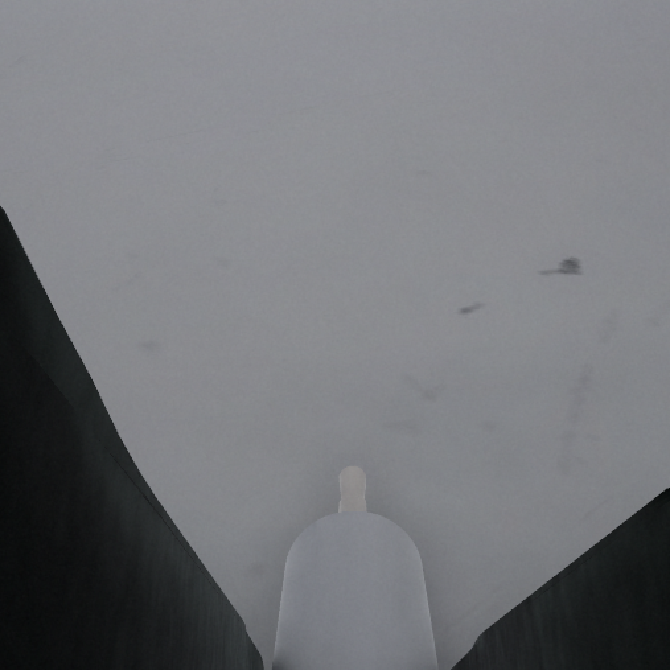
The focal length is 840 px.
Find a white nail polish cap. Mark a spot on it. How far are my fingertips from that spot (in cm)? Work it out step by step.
Where the fingertips would meet: pixel (355, 631), depth: about 8.0 cm
White nail polish cap: pixel (348, 636), depth: about 7.1 cm
Ahead = object depth - fingertip depth = 7.1 - 8.0 = -0.9 cm
Right of the fingertips: about -0.1 cm
Down from the fingertips: about -0.3 cm
Total distance = sqrt(ahead^2 + right^2 + down^2) = sqrt((-0.9)^2 + (-0.1)^2 + (-0.3)^2) = 1.0 cm
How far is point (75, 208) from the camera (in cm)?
21.9
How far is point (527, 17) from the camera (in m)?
0.34
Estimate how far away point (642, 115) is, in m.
0.26
